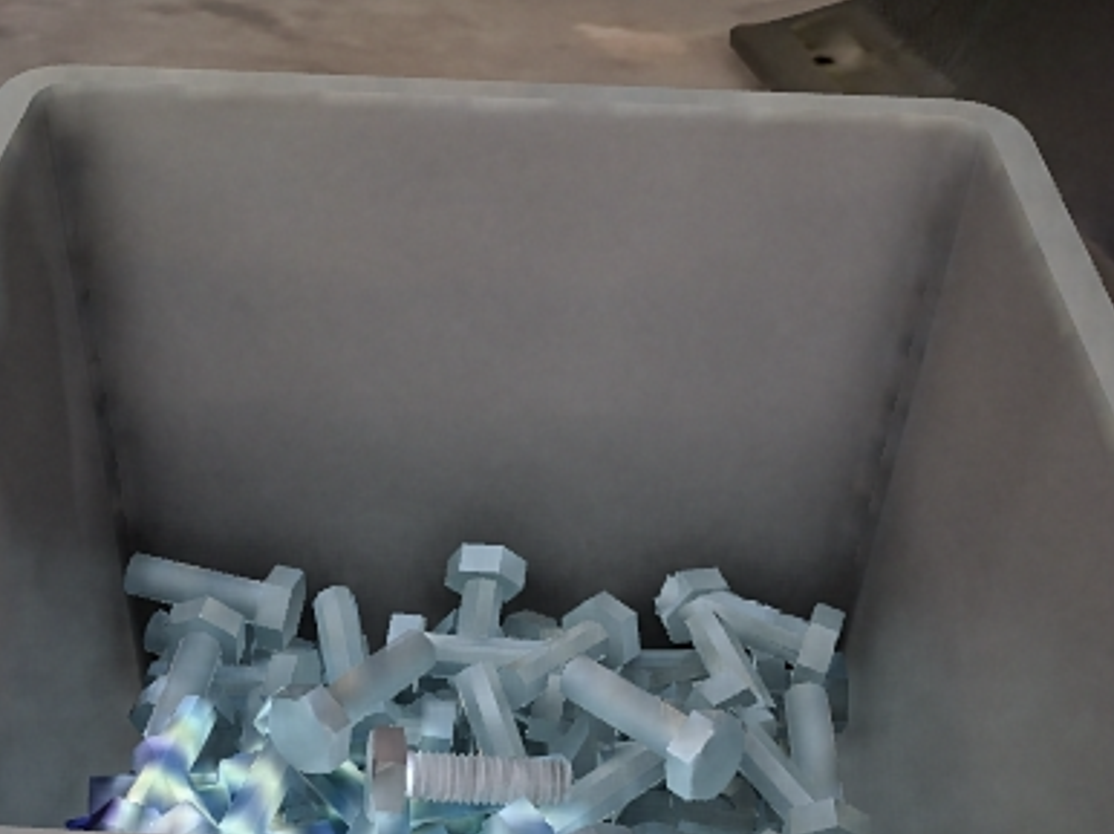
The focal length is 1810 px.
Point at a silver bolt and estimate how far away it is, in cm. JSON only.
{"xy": [463, 777], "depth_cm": 21.2}
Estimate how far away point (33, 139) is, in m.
0.22
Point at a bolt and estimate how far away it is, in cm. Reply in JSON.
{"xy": [630, 708], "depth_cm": 22.1}
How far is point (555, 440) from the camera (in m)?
0.25
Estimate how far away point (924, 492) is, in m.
0.23
